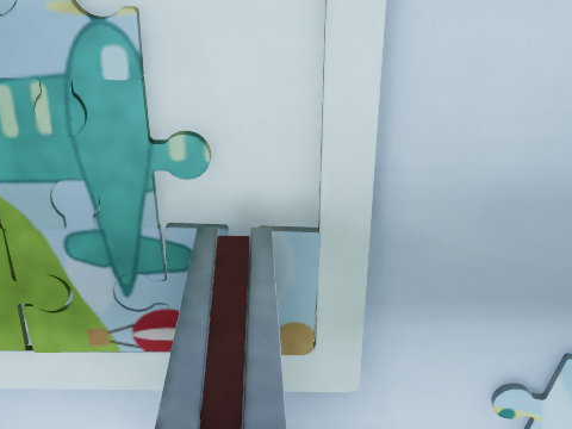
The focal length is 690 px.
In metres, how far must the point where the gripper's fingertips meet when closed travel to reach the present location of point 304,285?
0.01

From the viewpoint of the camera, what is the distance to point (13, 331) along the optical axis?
137mm

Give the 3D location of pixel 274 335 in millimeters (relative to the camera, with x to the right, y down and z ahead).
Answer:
(-2, 17, 97)

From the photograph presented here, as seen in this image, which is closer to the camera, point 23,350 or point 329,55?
point 329,55

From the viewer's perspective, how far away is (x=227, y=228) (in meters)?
0.13

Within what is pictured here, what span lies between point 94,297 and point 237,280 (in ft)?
0.13

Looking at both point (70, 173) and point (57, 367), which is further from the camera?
point (57, 367)

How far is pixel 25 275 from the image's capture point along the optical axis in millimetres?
130

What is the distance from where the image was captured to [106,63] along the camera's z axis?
11.1cm

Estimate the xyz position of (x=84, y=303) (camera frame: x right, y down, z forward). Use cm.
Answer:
(-3.9, 1.7, 13.3)

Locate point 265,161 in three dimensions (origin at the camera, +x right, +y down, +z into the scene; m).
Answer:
(-0.004, -0.009, 0.121)

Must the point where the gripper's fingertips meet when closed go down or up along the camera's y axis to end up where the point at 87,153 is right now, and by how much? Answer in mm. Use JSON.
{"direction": "up", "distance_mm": 22}

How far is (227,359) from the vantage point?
0.10 meters

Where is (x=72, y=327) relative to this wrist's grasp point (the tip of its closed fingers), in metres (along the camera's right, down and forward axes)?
(-0.033, 0.010, 0.014)

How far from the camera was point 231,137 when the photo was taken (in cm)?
11.9

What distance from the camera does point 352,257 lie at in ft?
0.42

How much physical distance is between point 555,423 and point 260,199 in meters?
0.08

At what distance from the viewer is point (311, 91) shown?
115mm

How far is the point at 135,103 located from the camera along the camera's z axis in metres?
0.11

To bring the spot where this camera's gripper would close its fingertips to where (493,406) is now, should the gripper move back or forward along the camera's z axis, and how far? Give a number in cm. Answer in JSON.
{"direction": "forward", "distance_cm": 2.6}

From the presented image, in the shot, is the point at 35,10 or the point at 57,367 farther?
the point at 57,367

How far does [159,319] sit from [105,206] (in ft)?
0.09

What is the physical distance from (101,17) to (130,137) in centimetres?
2.0

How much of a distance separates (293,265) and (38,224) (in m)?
0.05
